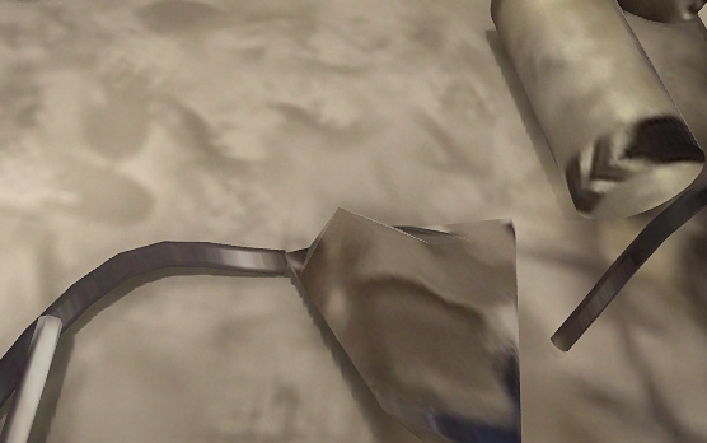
* **the small angular scrap located at (453, 381) depth:** 131 mm
* **the spot at pixel (645, 210) camera range:** 198 mm
* **the metal cylinder located at (560, 0) ↔ the small angular scrap located at (453, 381) distance:** 114 mm
* **camera range to the metal cylinder located at (560, 0):** 198 mm
* **the spot at pixel (594, 91) depth:** 183 mm
* **the spot at pixel (607, 115) range from camera:** 178 mm
* **the spot at pixel (403, 336) z distance from camera:** 135 mm
